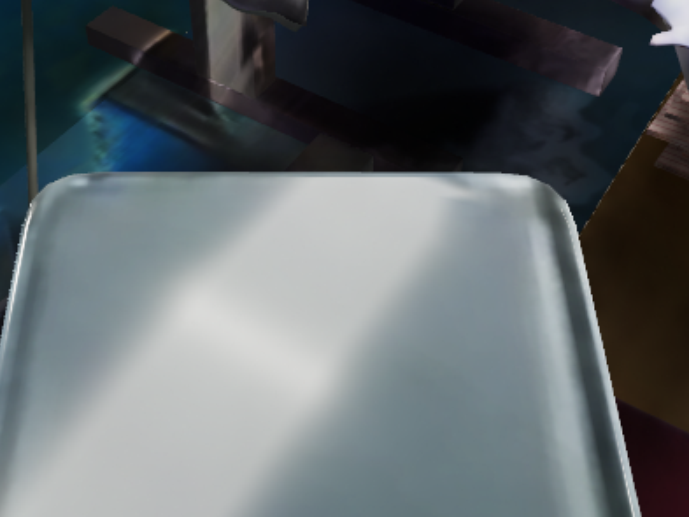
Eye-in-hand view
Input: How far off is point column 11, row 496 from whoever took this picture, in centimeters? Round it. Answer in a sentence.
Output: The distance from the camera to point column 11, row 496 is 11 cm.
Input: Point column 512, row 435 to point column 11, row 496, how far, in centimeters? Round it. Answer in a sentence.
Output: Measured point to point, point column 512, row 435 and point column 11, row 496 are 6 cm apart.
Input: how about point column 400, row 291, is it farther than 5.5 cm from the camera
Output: Yes.
